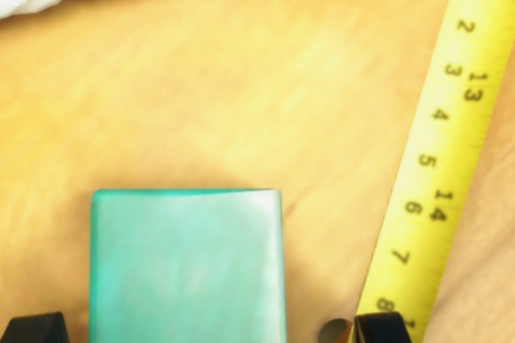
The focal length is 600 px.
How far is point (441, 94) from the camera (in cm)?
12.3
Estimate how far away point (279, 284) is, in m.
0.083
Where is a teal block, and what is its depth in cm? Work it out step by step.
Location: (182, 298)
Edge pixels: (88, 326), (286, 326)
Apparent size = 286 - 88 = 198 px
Real size ≈ 2.7 cm
Distance from the camera = focal length × real size / apparent size = 600 × 2.7 / 198 = 8.2 cm
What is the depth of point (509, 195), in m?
0.122
